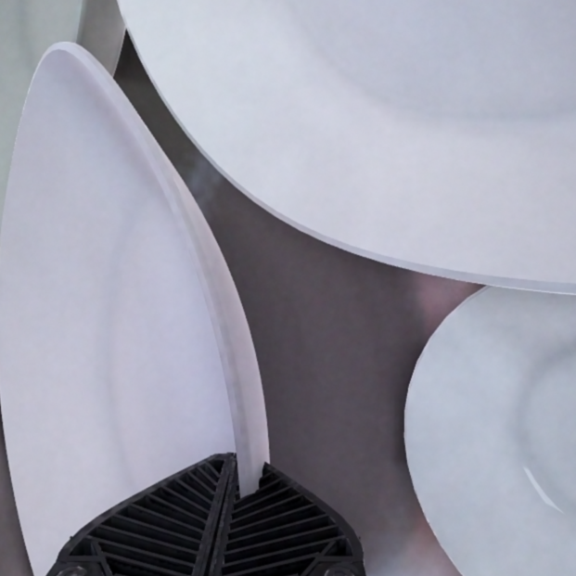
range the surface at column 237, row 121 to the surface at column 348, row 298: 5cm
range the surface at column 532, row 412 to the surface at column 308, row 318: 6cm
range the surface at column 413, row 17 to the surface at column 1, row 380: 19cm
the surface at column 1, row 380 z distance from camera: 20cm
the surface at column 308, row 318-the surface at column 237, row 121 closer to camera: the surface at column 237, row 121
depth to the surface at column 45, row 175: 18cm
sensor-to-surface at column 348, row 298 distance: 14cm
